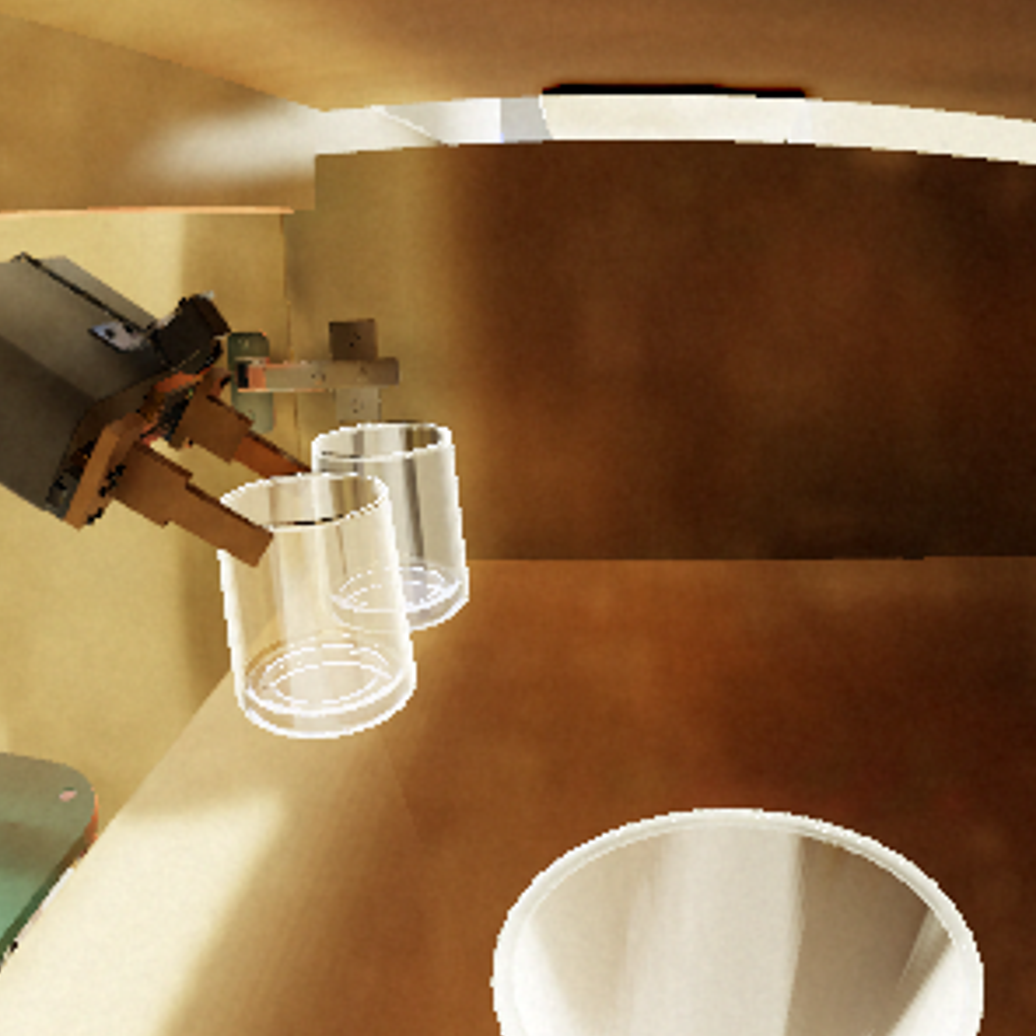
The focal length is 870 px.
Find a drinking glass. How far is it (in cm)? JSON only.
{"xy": [330, 575], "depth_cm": 30.7}
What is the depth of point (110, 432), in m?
0.25
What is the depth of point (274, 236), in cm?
45.8
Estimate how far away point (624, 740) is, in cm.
32.7
